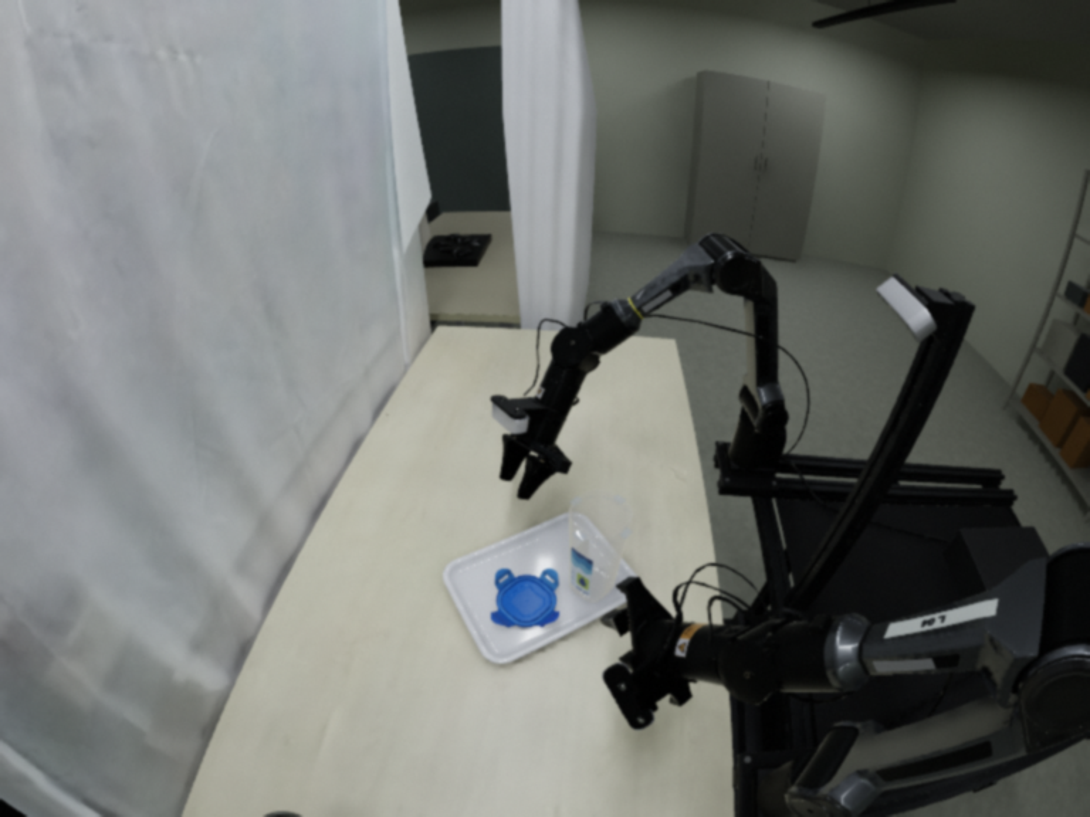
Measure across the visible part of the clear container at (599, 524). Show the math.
Real size ~ 7.1 cm
Opposite edges: (569, 546), (624, 546)
Apparent size = 624 - 569 = 55 px
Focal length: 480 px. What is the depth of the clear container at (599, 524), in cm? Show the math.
Distance from the camera = focal length * real size / apparent size = 480 * 7.1 / 55 = 62.0 cm
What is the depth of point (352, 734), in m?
0.480
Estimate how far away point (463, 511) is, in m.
0.804
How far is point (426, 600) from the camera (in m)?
0.658
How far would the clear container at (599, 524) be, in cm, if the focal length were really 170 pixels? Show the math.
Distance from the camera = focal length * real size / apparent size = 170 * 7.1 / 55 = 21.9 cm
